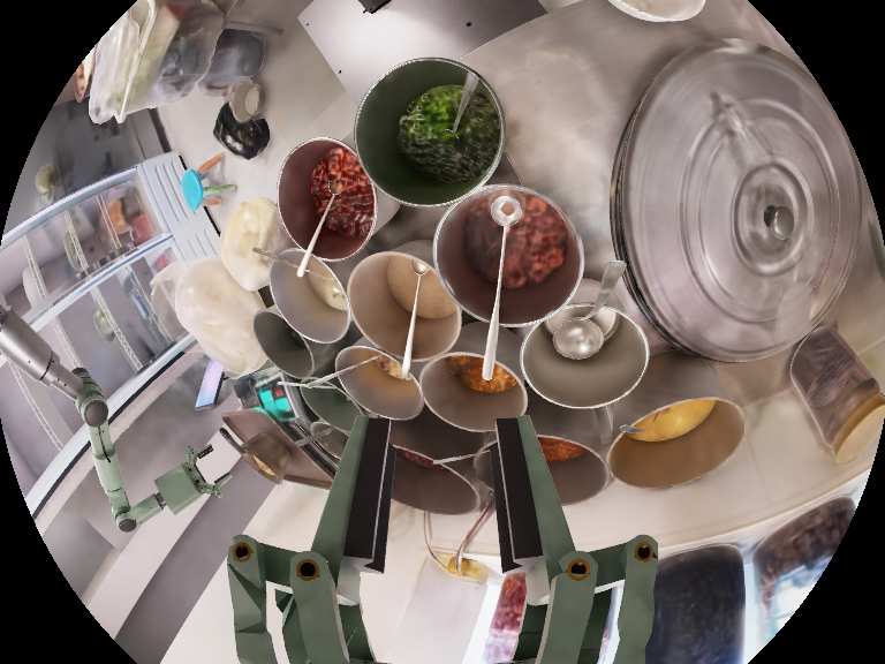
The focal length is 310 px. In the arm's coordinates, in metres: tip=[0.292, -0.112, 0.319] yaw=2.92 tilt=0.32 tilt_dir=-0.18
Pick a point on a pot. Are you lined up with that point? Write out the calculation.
Pot: pixel (512, 314)
Where the gripper would land: (519, 236)
Error right in the image ≈ 0.006 m, ignoring height (the point only appears left of the landing spot because of the viewpoint)
Error up in the image ≈ -0.065 m
Image right, in the arm's axes = (cos(yaw), sin(yaw)) = (cos(2.92), sin(2.92)) = (-0.976, 0.220)
Image up, in the arm's axes = (-sin(yaw), cos(yaw)) = (-0.220, -0.976)
Move = error right × image right + error up × image up = 0.006 × (-0.976, 0.220) + (-0.065) × (-0.220, -0.976) = (0.008, 0.065) m
Target = tip + move = (0.292, -0.112) + (0.008, 0.065) = (0.300, -0.047) m
Length of the move = √(0.008² + 0.065²) = 0.065 m
Lined up (within 0.02 m)? 0.065 ≥ 0.02, so no
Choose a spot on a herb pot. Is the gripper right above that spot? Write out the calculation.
Herb pot: pixel (379, 96)
Where the gripper would land: (519, 236)
Error right in the image ≈ -0.127 m
Error up in the image ≈ 0.142 m
Image right, in the arm's axes = (cos(yaw), sin(yaw)) = (cos(2.92), sin(2.92)) = (-0.976, 0.220)
Image up, in the arm's axes = (-sin(yaw), cos(yaw)) = (-0.220, -0.976)
Move = error right × image right + error up × image up = -0.127 × (-0.976, 0.220) + 0.142 × (-0.220, -0.976) = (0.093, -0.167) m
Target = tip + move = (0.292, -0.112) + (0.093, -0.167) = (0.385, -0.279) m
Length of the move = √(0.093² + (-0.167)²) = 0.191 m
Lined up (within 0.02 m)? 0.191 ≥ 0.02, so no
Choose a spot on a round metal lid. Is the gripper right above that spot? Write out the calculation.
Round metal lid: pixel (718, 178)
Where the gripper would land: (519, 236)
Error right in the image ≈ 0.198 m
Error up in the image ≈ 0.108 m
Image right, in the arm's axes = (cos(yaw), sin(yaw)) = (cos(2.92), sin(2.92)) = (-0.976, 0.220)
Image up, in the arm's axes = (-sin(yaw), cos(yaw)) = (-0.220, -0.976)
Move = error right × image right + error up × image up = 0.198 × (-0.976, 0.220) + 0.108 × (-0.220, -0.976) = (-0.217, -0.062) m
Target = tip + move = (0.292, -0.112) + (-0.217, -0.062) = (0.075, -0.174) m
Length of the move = √((-0.217)² + (-0.062)²) = 0.226 m
Lined up (within 0.02 m)? 0.226 ≥ 0.02, so no
